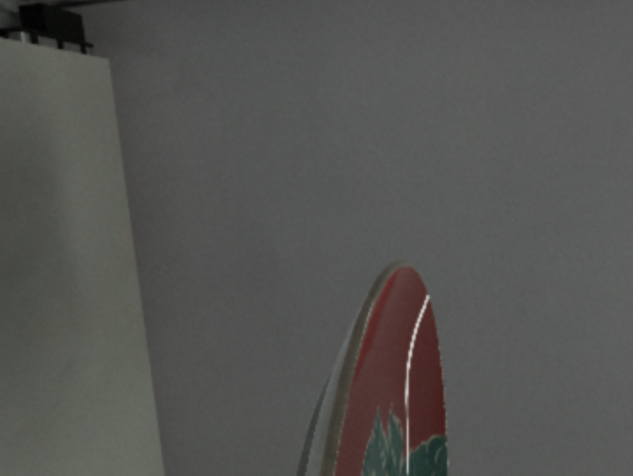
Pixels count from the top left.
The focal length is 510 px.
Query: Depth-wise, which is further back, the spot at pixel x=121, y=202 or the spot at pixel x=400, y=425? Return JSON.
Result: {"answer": "spot at pixel x=121, y=202"}
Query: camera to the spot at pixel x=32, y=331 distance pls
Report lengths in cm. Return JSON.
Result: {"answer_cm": 35.7}
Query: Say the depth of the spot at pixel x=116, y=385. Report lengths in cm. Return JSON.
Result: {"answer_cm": 45.8}
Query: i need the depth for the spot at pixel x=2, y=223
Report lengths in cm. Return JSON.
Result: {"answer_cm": 33.3}
